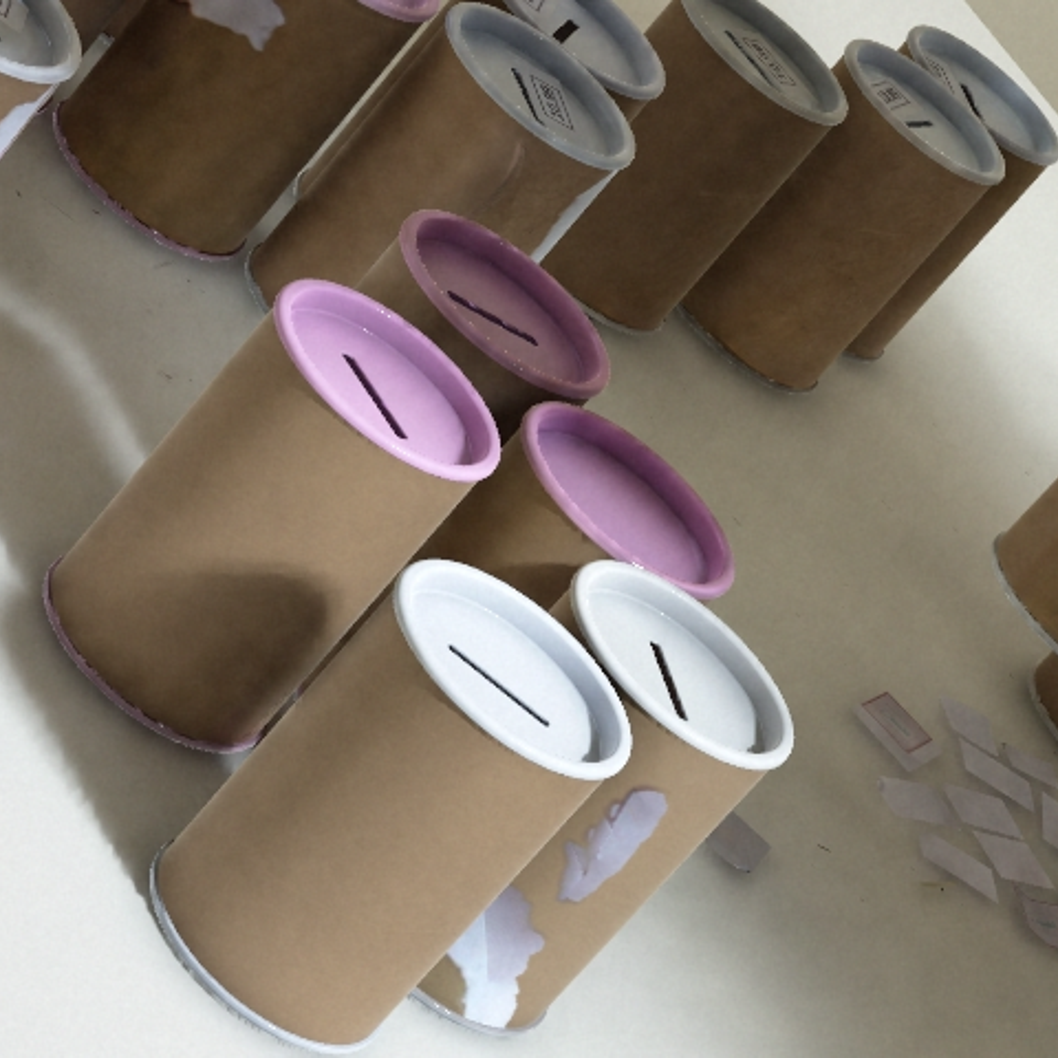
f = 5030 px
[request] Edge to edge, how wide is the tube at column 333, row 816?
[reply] 0.07 metres
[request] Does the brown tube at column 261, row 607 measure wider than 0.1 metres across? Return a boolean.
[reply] false
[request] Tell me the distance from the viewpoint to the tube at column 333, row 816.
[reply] 1.22 metres
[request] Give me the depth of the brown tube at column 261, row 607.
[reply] 1.30 metres
